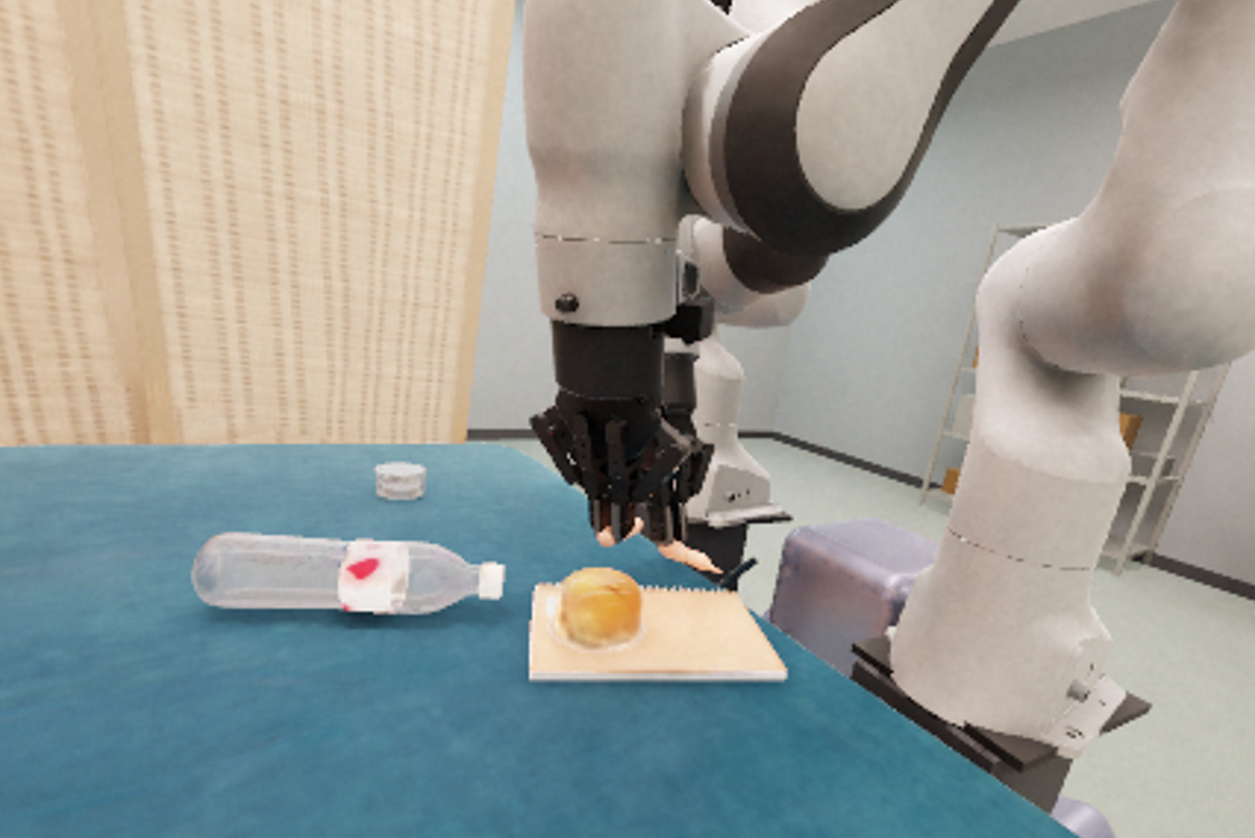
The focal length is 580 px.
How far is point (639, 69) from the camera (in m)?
0.289
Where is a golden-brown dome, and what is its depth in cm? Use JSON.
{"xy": [589, 618], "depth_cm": 47.6}
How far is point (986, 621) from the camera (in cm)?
45.1
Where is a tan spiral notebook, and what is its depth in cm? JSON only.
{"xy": [718, 624], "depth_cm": 55.5}
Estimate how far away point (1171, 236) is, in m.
0.309
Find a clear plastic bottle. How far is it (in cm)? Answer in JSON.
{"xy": [227, 563], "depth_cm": 45.8}
